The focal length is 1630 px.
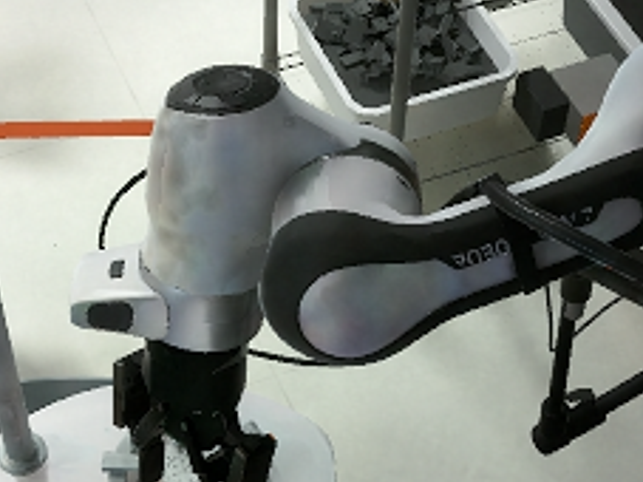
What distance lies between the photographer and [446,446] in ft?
8.070

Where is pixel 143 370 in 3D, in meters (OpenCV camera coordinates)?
(-0.124, 0.090, 1.132)

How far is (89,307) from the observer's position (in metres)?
1.068

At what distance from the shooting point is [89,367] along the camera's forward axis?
2.534 m

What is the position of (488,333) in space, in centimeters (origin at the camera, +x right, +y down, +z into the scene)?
(26.7, 14.7, 260.3)

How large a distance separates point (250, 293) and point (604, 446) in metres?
1.511

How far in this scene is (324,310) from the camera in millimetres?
949

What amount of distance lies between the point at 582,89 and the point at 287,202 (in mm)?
1754

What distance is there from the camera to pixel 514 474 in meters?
2.431

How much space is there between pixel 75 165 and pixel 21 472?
148.2 cm

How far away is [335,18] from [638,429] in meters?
0.848

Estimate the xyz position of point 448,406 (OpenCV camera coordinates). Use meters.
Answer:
(0.197, 0.255, 2.508)

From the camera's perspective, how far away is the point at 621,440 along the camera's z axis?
2477mm

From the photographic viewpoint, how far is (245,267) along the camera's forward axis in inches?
41.39

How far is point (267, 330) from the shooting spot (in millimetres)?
2592

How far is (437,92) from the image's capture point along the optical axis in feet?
8.634
